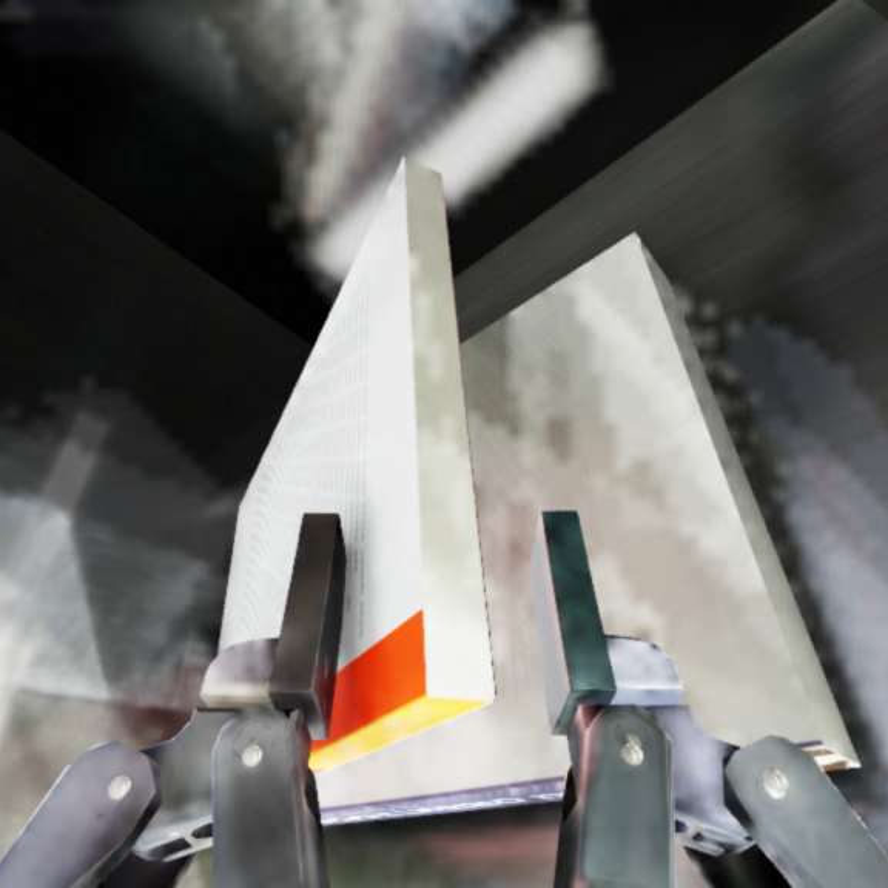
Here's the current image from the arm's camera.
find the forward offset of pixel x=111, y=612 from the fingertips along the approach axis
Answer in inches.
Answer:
Approximately 2.0 inches
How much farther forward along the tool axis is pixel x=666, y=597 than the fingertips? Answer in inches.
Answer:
Approximately 0.3 inches
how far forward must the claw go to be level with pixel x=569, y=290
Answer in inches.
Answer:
Approximately 5.6 inches
